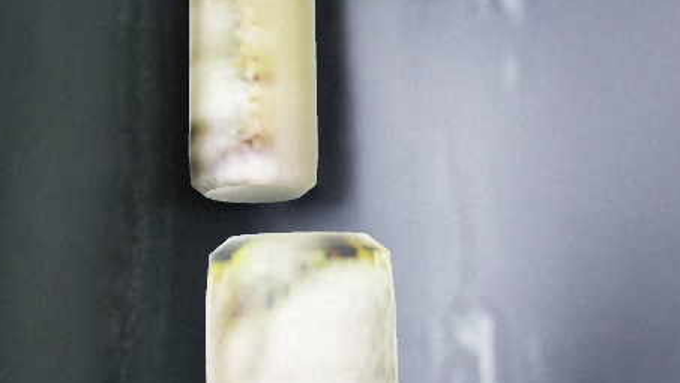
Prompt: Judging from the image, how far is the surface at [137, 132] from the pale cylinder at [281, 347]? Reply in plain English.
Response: Straight-line distance, the surface at [137, 132] to the pale cylinder at [281, 347]: 4.6 in.

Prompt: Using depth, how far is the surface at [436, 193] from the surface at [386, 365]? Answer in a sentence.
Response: A straight line from the surface at [436, 193] to the surface at [386, 365] would be 3.6 in long.

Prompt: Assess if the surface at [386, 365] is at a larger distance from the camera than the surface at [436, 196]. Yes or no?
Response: No

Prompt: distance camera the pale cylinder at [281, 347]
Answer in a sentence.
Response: The pale cylinder at [281, 347] has a depth from the camera of 3.9 in.

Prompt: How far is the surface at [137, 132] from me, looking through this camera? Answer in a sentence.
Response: The surface at [137, 132] lies at roughly 8.0 in from the camera.

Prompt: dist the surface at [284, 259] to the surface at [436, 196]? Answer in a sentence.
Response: The surface at [284, 259] and the surface at [436, 196] are 3.8 in apart.

